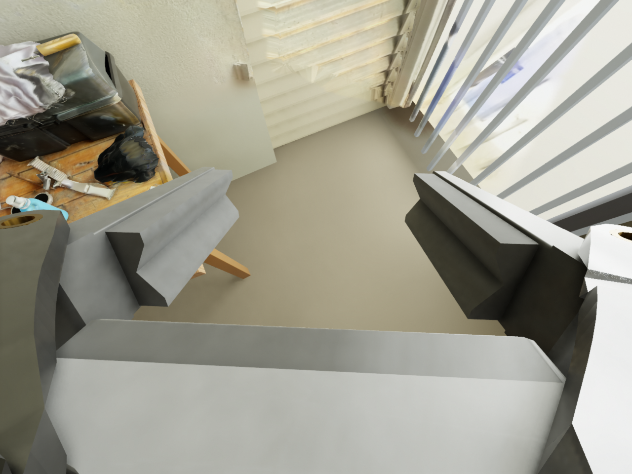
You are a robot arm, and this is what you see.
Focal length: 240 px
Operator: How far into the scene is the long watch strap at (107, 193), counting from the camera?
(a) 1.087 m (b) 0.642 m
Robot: b
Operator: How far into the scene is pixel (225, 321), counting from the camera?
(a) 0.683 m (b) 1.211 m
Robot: b
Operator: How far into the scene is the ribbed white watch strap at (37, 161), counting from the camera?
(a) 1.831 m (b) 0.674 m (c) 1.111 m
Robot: b
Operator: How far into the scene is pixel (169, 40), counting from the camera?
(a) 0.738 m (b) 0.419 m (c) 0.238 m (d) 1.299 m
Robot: a
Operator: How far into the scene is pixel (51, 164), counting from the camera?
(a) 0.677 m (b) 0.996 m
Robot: a
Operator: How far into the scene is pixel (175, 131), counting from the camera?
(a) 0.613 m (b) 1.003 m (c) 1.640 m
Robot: b
